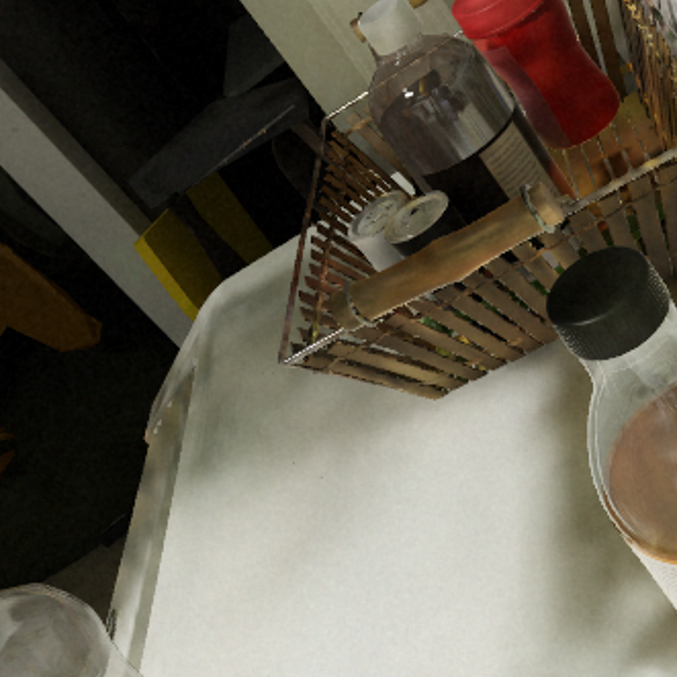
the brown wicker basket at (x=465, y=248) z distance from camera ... 0.412 metres
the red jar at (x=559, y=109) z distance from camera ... 0.664 metres
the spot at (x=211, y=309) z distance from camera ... 0.913 metres
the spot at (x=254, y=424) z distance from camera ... 0.722 metres
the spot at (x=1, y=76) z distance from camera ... 1.932 metres
